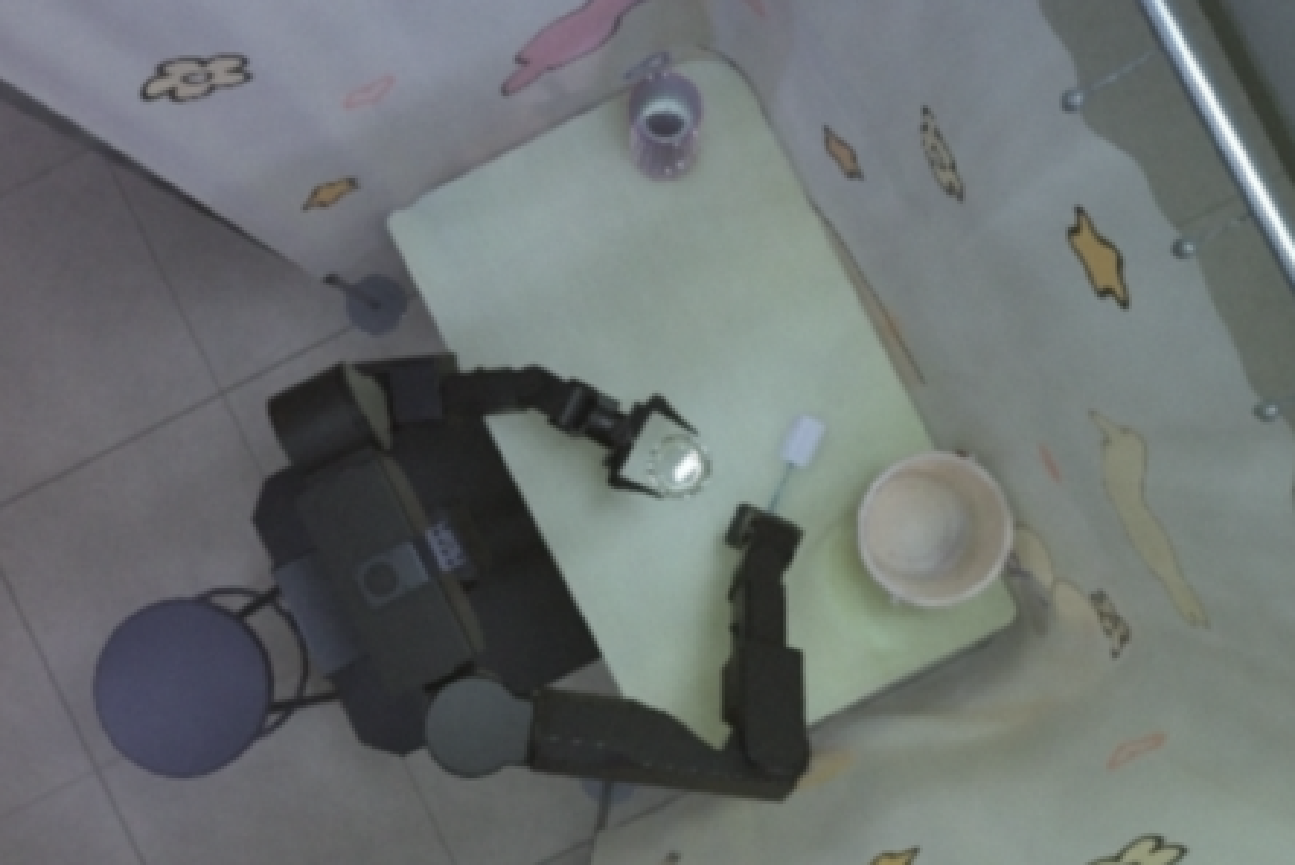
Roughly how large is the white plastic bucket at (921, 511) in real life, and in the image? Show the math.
Actual size ~ 21.7 cm
Opposite edges: (856, 528), (1012, 528)
Size in pixels = 1012 - 856 = 156 px
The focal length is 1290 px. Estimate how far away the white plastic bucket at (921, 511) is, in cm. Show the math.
Distance from the camera = focal length * actual size / size in pixels = 1290 * 21.7 / 156 = 179.4 cm
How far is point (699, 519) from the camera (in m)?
1.987
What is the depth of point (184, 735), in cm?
228.9
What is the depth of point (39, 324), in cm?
277.5
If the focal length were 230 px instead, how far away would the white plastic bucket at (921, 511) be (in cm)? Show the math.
Distance from the camera = focal length * actual size / size in pixels = 230 * 21.7 / 156 = 32.0 cm
